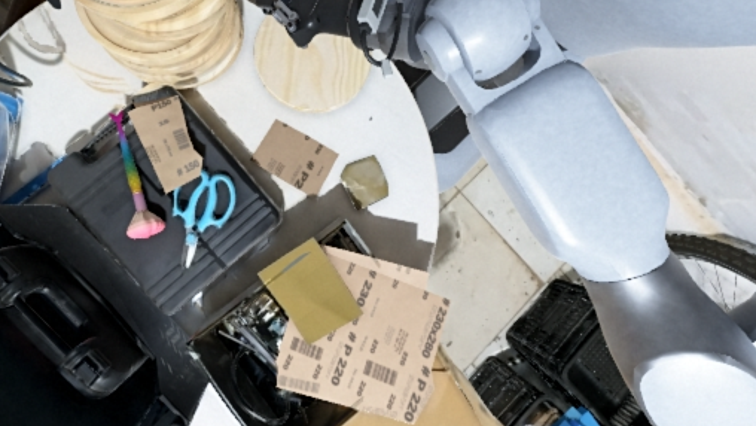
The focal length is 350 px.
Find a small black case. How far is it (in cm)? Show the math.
Position in the image: (64, 310)
Edges: (41, 331), (87, 287)
Span in pixels = sqrt((87 - 41)^2 + (331 - 287)^2) = 64 px
True span ≈ 7.7 cm
Distance = focal length * true span / span in pixels = 350 * 7.7 / 64 = 42.1 cm
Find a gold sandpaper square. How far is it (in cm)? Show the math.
Position in the image: (320, 304)
Edges: (285, 254), (336, 330)
Span in pixels = sqrt((336 - 285)^2 + (330 - 254)^2) = 92 px
True span ≈ 12.9 cm
Distance = focal length * true span / span in pixels = 350 * 12.9 / 92 = 49.1 cm
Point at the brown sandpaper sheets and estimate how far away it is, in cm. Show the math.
Position in the image: (401, 319)
Edges: (346, 405), (383, 274)
Span in pixels = sqrt((383 - 346)^2 + (405 - 274)^2) = 136 px
True span ≈ 18.7 cm
Distance = focal length * true span / span in pixels = 350 * 18.7 / 136 = 48.1 cm
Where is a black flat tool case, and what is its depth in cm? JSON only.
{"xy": [215, 253], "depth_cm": 51.9}
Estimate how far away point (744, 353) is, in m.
0.248
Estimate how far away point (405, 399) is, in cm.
48.0
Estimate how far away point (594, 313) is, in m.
1.105
